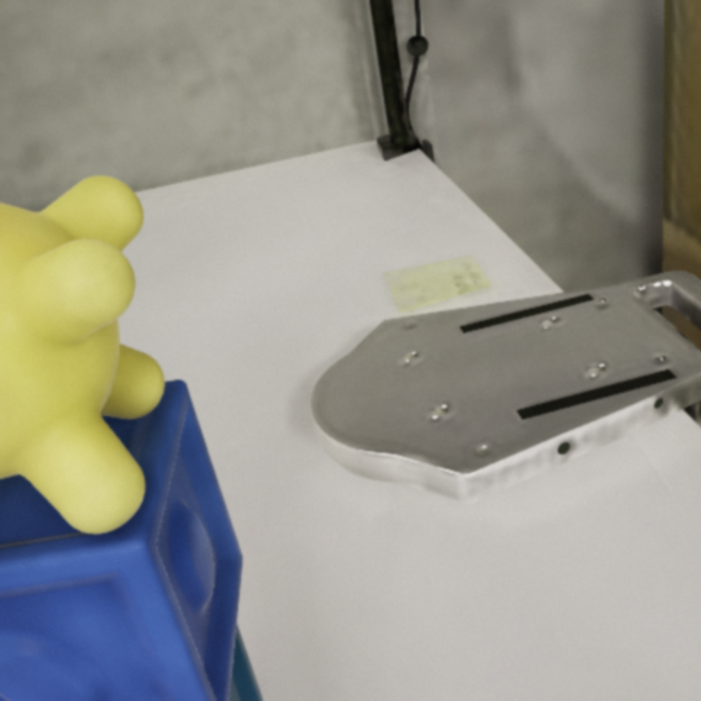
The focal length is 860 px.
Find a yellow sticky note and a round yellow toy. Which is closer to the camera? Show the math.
Yellow sticky note: at (416, 294), depth ≈ 68.2 cm
Round yellow toy: at (2, 341), depth ≈ 12.6 cm
Compare the depths: 12.6 < 68.2
Closer to the camera: round yellow toy
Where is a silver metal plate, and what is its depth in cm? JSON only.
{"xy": [494, 371], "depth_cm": 53.1}
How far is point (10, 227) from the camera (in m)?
0.14
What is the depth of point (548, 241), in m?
1.33
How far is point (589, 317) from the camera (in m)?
0.57
